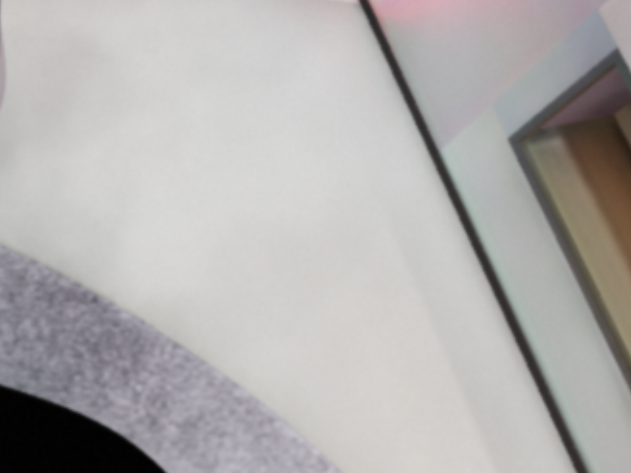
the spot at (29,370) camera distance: 1.6 meters
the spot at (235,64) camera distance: 2.0 meters
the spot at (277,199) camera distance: 1.9 meters
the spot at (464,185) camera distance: 2.0 meters
